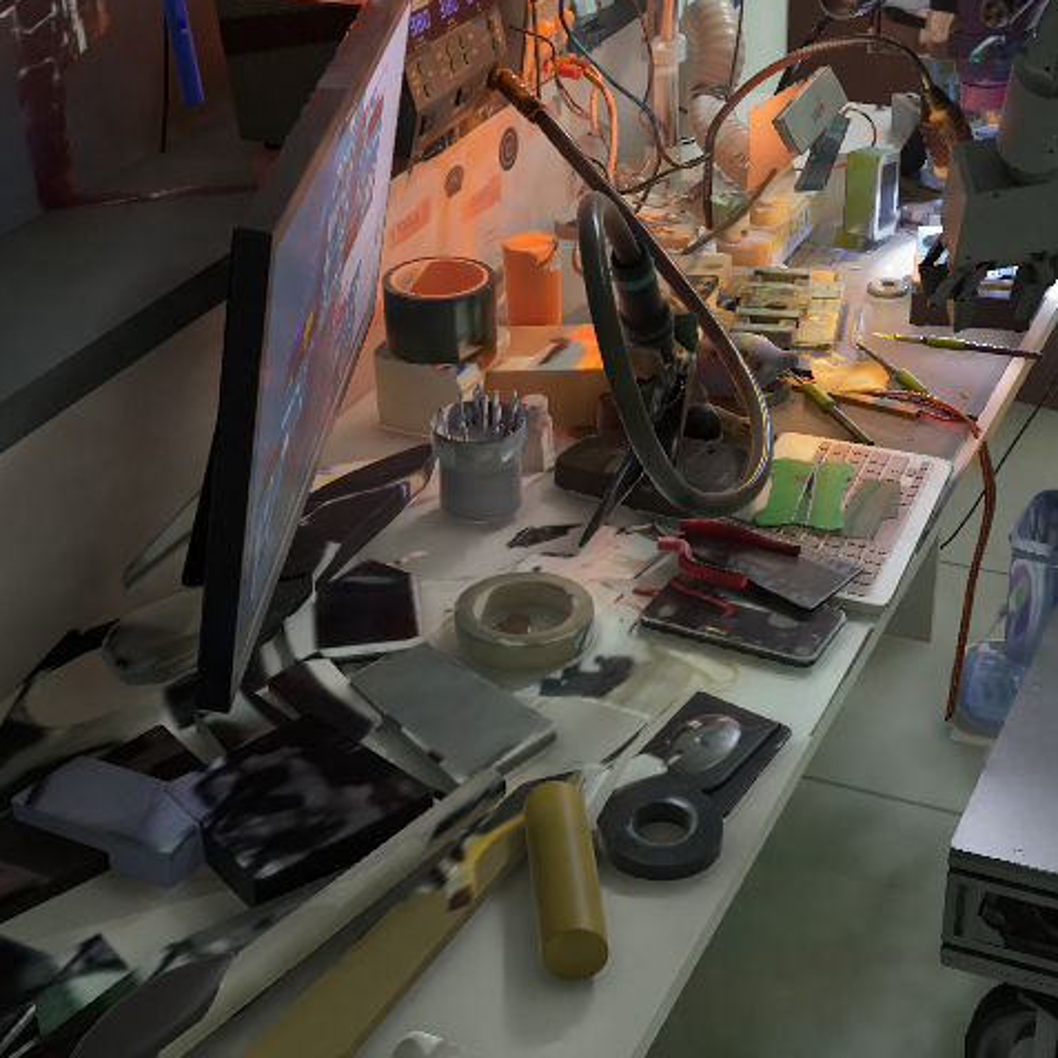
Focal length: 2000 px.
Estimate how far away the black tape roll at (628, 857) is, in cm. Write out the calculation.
Physical size ≈ 7.7 cm
Edges: (598, 831), (722, 831)
Size in pixels = 722 - 598 = 124 px
Depth = focal length · physical size / size in pixels = 2000 · 7.7 / 124 = 124.2 cm
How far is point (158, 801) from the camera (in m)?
1.26
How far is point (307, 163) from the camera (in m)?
1.18
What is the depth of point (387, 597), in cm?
151.2
